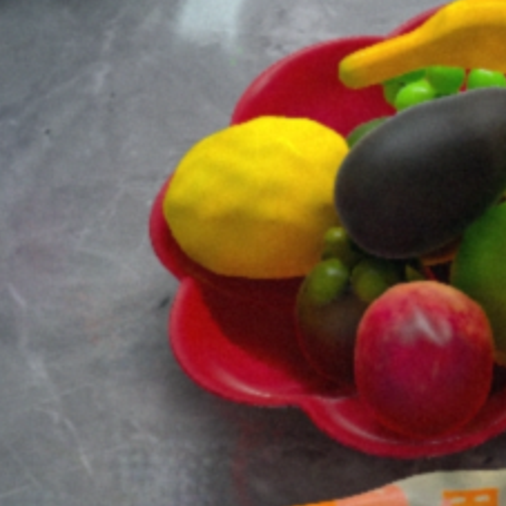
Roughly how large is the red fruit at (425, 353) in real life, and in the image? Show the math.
True size ≈ 5.6 cm
Opposite edges: (381, 421), (465, 295)
Apparent size = √((465 − 381)² + (421 − 295)²) = 151 px
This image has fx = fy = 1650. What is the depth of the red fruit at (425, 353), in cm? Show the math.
Distance from the camera = focal length × true size / apparent size = 1650 × 5.6 / 151 = 61.2 cm
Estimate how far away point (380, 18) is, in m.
0.844
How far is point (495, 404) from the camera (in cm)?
64.0
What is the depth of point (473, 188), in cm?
63.0
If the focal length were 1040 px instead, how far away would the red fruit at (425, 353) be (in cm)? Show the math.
Distance from the camera = focal length × true size / apparent size = 1040 × 5.6 / 151 = 38.6 cm
